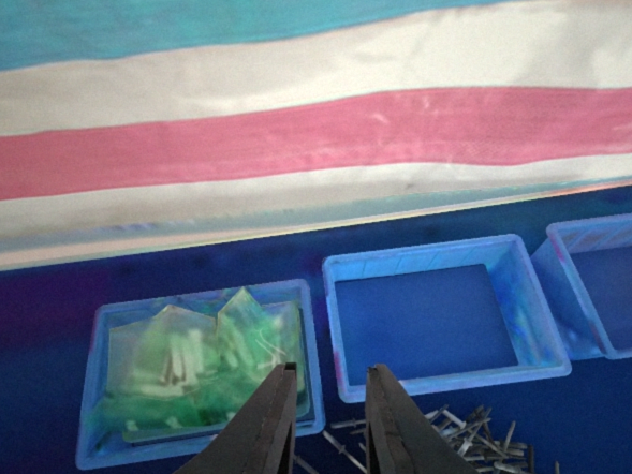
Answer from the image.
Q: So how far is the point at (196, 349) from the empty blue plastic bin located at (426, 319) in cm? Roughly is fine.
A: 17
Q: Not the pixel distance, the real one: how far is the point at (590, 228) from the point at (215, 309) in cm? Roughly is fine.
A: 29
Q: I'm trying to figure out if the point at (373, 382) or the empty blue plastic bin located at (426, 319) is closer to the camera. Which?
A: point at (373, 382)
